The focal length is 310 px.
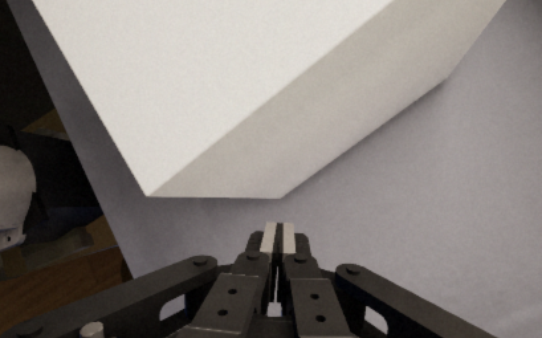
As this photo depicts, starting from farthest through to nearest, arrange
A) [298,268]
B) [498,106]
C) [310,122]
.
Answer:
[498,106] > [310,122] > [298,268]

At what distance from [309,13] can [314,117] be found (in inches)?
2.53

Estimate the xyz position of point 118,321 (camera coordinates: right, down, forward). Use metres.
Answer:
(-0.040, 0.041, 0.080)

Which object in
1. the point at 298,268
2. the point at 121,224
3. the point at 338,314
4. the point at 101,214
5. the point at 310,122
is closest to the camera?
the point at 338,314

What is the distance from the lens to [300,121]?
168 millimetres

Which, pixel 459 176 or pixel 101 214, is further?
pixel 101 214

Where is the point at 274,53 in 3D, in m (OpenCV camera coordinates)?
(0.002, -0.046, 0.124)

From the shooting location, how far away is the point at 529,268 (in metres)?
0.298

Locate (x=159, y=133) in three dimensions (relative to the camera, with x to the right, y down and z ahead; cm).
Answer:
(-4.8, -1.5, 13.4)

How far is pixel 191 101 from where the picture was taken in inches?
5.18

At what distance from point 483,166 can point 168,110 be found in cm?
32.6

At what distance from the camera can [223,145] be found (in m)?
0.134

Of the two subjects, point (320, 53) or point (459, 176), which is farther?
point (459, 176)

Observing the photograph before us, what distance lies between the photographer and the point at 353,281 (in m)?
0.097

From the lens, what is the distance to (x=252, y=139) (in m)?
0.149

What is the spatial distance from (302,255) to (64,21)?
159 millimetres

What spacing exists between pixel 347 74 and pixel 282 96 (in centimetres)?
4.3

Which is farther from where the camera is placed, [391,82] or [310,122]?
[391,82]

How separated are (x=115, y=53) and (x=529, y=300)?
1.334 feet

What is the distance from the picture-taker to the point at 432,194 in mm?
329

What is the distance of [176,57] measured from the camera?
0.136 m

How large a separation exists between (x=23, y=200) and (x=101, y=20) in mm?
440

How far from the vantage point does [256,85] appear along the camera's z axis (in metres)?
0.125
